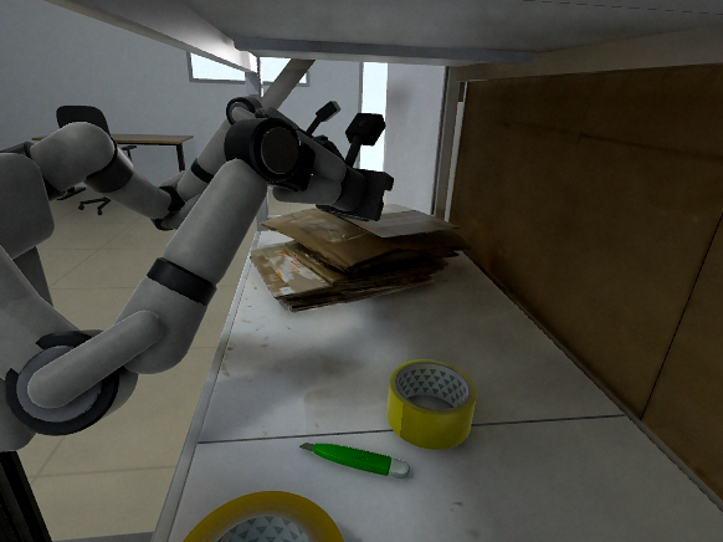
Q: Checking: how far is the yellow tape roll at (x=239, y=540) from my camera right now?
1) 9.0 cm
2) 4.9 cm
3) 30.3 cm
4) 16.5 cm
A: 3)
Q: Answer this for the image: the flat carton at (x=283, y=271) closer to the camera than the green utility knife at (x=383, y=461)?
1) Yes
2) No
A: 2)
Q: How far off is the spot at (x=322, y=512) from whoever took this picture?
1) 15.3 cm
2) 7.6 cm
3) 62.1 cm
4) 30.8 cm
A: 4)
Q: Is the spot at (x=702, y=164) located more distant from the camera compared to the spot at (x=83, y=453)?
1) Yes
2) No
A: 2)
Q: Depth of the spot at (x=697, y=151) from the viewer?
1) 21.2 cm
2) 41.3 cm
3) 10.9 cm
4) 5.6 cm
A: 2)
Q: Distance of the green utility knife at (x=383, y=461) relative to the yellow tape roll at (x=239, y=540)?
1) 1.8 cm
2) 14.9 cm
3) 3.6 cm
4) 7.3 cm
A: 2)
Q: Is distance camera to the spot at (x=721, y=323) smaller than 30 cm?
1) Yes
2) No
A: 2)
